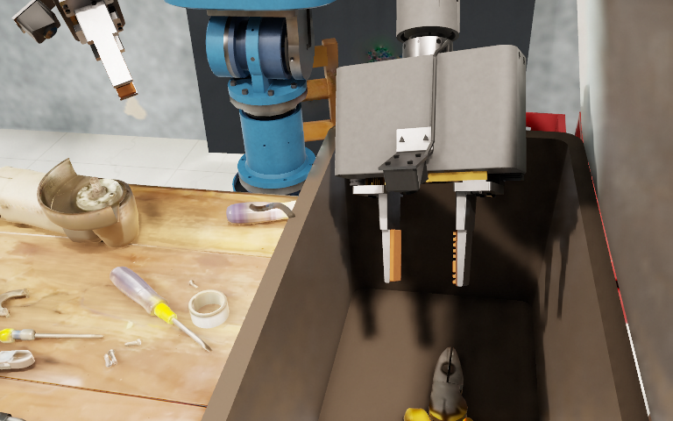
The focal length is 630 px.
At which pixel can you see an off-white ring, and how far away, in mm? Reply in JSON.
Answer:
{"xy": [196, 304], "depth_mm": 660}

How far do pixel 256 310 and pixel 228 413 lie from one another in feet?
0.25

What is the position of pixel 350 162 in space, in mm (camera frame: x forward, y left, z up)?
(468, -10, 36)

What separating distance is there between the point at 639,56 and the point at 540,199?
0.33 meters

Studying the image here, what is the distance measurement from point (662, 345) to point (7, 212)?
74.3cm

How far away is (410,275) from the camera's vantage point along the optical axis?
2.145 ft

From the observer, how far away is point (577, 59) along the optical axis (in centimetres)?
209.5

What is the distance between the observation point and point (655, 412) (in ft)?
0.97

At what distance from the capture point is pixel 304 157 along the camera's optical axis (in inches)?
41.59

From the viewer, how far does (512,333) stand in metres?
0.61

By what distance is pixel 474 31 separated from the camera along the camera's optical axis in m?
2.01

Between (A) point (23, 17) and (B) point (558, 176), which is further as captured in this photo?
(B) point (558, 176)

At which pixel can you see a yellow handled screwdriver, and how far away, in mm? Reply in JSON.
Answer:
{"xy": [31, 334], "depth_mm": 634}

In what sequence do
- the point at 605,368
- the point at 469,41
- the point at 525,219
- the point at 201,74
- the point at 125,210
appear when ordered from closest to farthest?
the point at 605,368
the point at 525,219
the point at 125,210
the point at 469,41
the point at 201,74

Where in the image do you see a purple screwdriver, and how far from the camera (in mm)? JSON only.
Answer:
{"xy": [123, 275], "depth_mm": 685}

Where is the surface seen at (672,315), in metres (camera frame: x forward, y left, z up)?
(0.239, -0.128, -0.040)

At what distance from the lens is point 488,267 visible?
63.1 centimetres

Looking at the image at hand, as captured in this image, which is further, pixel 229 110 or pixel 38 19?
pixel 229 110

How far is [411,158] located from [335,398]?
24.7cm

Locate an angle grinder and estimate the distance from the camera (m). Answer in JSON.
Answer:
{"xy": [20, 203], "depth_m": 0.752}

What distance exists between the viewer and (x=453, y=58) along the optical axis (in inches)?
17.07
